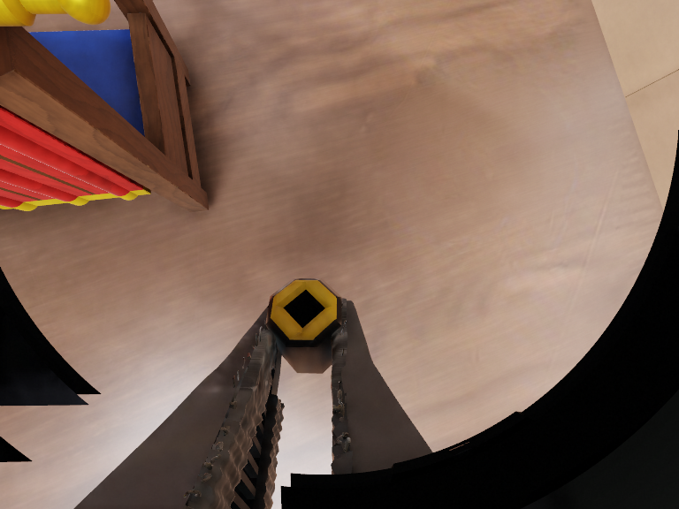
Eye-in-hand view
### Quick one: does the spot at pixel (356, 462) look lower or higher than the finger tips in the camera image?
Lower.

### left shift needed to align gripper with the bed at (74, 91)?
Yes.

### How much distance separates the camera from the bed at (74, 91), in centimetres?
7.6 cm.

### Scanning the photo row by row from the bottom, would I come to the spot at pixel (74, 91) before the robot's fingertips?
No.

